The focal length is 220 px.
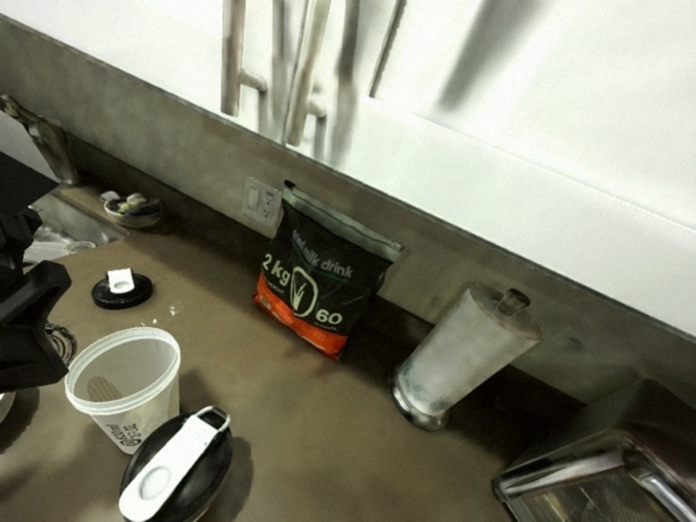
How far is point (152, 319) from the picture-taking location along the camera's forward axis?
0.47 m

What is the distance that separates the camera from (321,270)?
44.9 cm

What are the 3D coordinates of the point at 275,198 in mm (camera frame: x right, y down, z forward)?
(-199, -169, 603)

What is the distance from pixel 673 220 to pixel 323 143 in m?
0.24

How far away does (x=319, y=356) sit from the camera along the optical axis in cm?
53.2

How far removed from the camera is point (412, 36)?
0.473ft

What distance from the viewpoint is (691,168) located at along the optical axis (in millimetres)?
129

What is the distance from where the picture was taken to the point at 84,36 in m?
0.22

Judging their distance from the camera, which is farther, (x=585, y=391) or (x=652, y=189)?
(x=585, y=391)

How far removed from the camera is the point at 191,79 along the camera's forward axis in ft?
0.65

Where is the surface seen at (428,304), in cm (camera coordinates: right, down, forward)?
(21.5, 11.5, 59.2)

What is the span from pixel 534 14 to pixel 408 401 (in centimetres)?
59.3

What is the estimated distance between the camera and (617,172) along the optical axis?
5.50 inches

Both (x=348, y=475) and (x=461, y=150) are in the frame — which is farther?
(x=348, y=475)

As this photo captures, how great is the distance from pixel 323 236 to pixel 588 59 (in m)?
0.38

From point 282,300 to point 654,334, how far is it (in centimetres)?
78.1

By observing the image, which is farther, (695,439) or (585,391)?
(585,391)
